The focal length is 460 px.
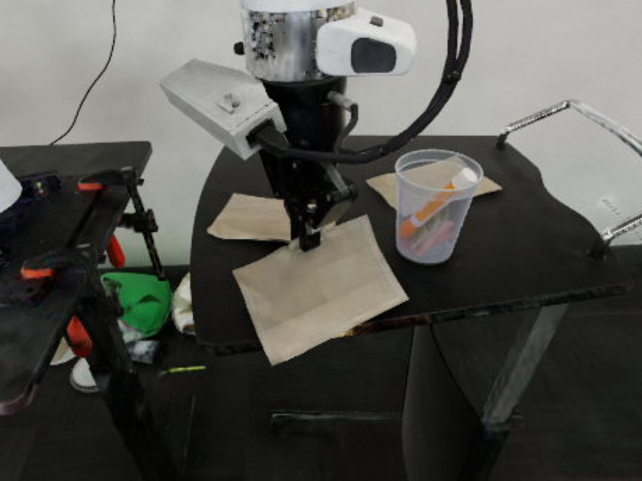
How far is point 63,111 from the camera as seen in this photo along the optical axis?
1413mm

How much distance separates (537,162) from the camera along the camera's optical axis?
5.646 feet

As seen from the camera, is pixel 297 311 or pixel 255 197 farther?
pixel 255 197

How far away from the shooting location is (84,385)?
1.511m

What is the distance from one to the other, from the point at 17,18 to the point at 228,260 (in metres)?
1.209

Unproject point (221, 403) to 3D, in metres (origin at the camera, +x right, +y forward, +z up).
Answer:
(-0.334, 1.500, -0.545)

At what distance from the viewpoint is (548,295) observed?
0.524 meters

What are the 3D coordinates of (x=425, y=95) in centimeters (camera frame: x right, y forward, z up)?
(33.2, 151.8, 46.6)

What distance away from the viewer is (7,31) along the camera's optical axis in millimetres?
1252

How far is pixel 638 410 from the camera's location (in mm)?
1532

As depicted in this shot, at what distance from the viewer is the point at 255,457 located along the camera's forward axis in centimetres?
136.2

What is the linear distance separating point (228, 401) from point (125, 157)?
3.168 feet

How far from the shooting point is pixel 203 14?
1.290 meters

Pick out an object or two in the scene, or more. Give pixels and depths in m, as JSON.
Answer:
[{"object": "beige paper", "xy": [249, 211], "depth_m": 0.647}, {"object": "plastic cup", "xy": [435, 237], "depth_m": 0.530}]

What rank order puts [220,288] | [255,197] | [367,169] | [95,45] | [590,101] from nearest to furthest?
1. [220,288]
2. [255,197]
3. [367,169]
4. [95,45]
5. [590,101]

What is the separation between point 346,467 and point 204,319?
41.75 inches

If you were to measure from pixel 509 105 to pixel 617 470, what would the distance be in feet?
3.706

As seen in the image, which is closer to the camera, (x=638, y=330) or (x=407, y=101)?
(x=407, y=101)
